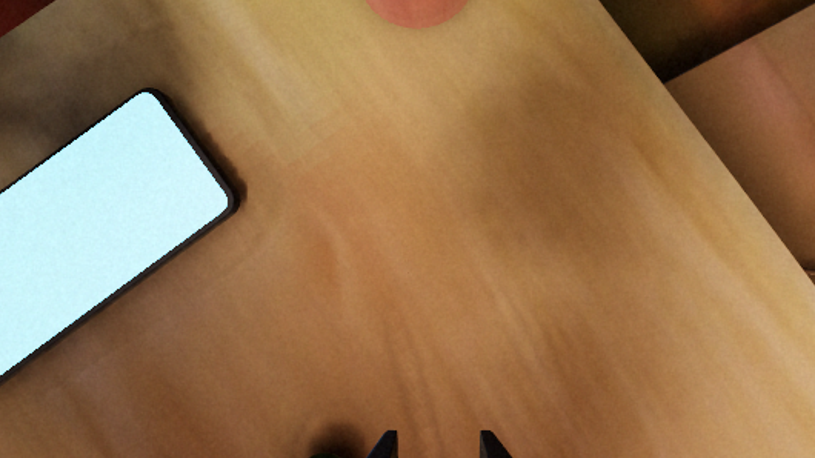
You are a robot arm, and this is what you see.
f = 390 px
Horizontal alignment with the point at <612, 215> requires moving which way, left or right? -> Right.
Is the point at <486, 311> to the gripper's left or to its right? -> Right.
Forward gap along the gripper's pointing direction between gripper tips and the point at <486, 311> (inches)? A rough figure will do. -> Roughly 3in.
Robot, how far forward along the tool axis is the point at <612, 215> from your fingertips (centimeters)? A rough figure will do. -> Roughly 10cm.
